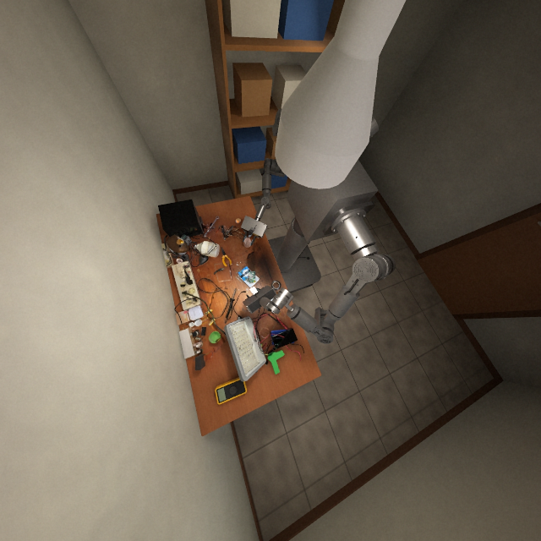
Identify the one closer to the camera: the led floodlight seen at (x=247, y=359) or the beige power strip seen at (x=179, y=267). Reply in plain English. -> The led floodlight, I think.
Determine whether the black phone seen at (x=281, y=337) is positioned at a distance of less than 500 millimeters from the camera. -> No
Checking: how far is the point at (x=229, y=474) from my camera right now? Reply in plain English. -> Depth: 1013 millimeters.
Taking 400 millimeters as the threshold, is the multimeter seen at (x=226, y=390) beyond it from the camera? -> Yes
